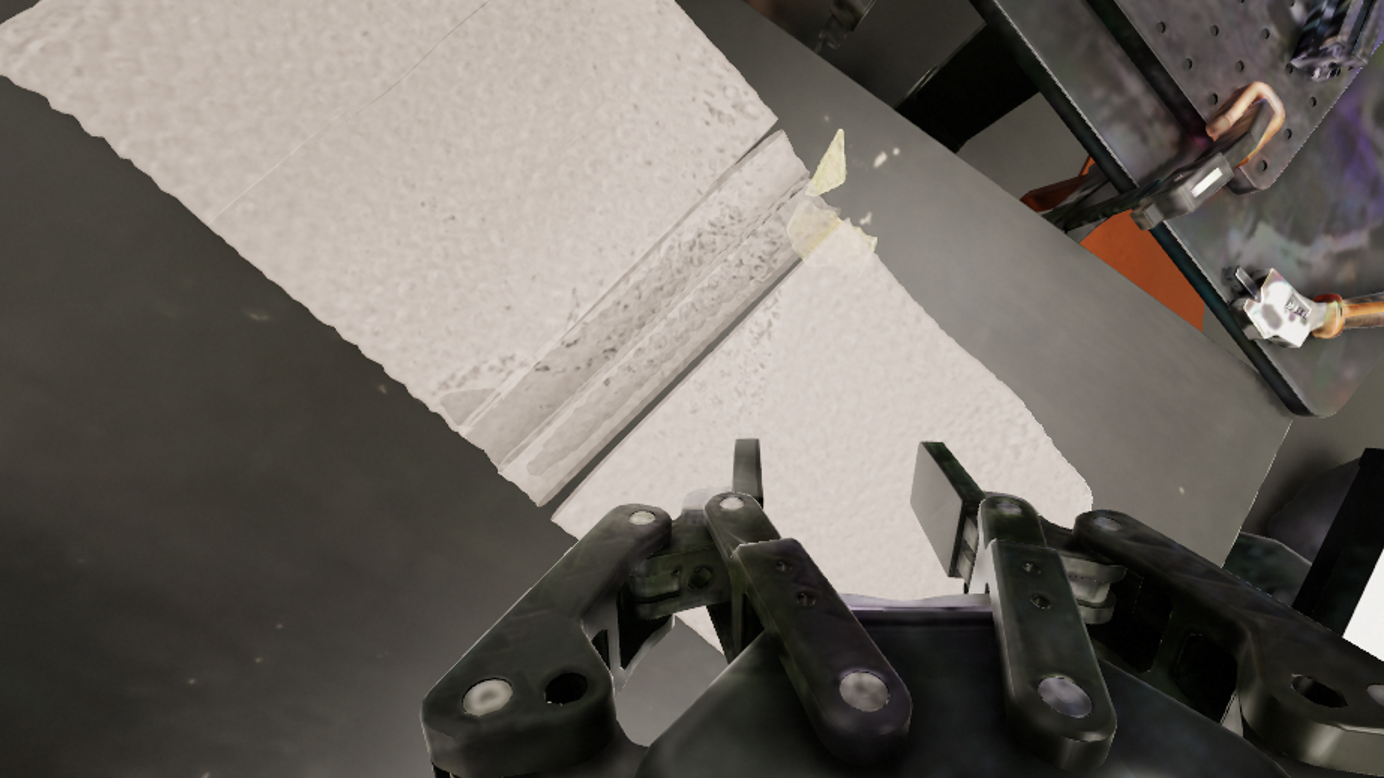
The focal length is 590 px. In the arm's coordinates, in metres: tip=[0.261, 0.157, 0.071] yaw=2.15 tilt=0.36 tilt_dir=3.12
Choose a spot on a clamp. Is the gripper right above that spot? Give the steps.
Clamp: pixel (1260, 116)
Going straight down, the gripper lands at: (741, 429)
Error right in the picture ≈ 0.270 m
Error up in the picture ≈ 0.170 m
Picture right, in the arm's axes = (cos(yaw), sin(yaw)) = (cos(2.15), sin(2.15)) = (-0.547, 0.837)
Picture up, in the arm's axes = (-sin(yaw), cos(yaw)) = (-0.837, -0.547)
Move = error right × picture right + error up × picture up = 0.270 × (-0.547, 0.837) + 0.170 × (-0.837, -0.547) = (-0.290, 0.133) m
Goal = tip + move = (0.261, 0.157) + (-0.290, 0.133) = (-0.029, 0.290) m
Length of the move = √((-0.290)² + 0.133²) = 0.319 m
Lined up (within 0.02 m)? 0.319 ≥ 0.02, so no
